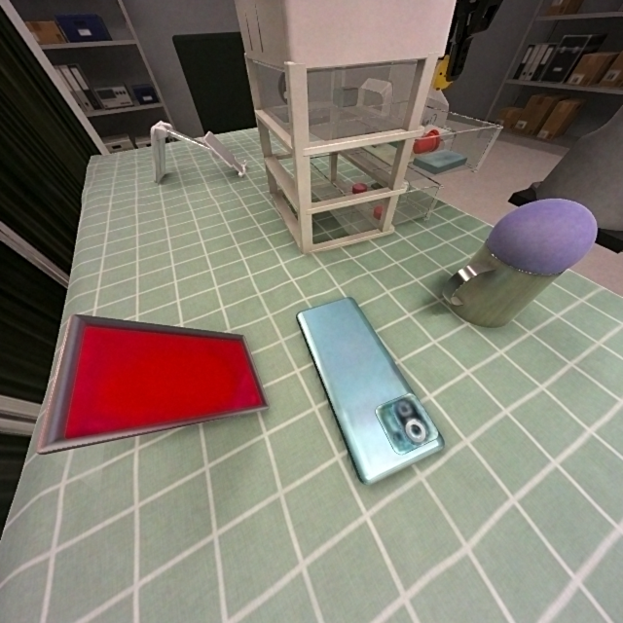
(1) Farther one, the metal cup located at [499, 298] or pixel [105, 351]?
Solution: the metal cup located at [499, 298]
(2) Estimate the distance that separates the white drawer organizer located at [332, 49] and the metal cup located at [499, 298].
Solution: around 25.5 cm
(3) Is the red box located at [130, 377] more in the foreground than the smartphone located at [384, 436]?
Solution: yes
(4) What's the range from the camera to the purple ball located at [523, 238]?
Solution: around 16.6 cm
